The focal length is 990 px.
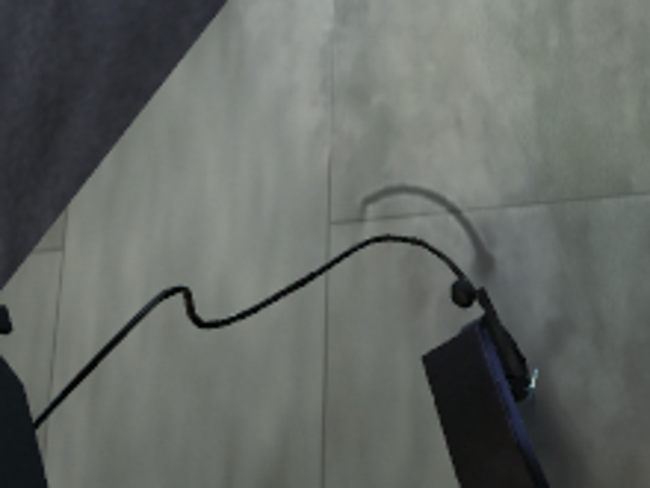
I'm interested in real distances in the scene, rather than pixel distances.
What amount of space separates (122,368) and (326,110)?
0.453 meters

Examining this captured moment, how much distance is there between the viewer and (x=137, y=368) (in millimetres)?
1431

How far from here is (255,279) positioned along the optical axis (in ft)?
4.393

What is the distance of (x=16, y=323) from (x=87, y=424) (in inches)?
8.29

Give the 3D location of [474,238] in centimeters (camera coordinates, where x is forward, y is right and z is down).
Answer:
(116.6, 17.5, -0.6)

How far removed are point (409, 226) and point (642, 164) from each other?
30.0cm

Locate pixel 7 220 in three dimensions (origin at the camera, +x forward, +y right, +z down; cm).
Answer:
(161.6, -47.4, -4.1)

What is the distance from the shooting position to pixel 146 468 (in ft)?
4.586

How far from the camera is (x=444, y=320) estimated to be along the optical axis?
1175 mm

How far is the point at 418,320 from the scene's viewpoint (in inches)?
47.06

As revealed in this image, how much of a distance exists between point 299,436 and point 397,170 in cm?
34.4

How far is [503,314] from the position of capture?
3.718 ft

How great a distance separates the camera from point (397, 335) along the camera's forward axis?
120.9 cm

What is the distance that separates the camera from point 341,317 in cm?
125.7

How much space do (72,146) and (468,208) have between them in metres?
0.674

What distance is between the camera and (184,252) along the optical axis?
141.3 cm

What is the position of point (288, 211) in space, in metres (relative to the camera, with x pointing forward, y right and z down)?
(1.324, -0.046, -0.043)
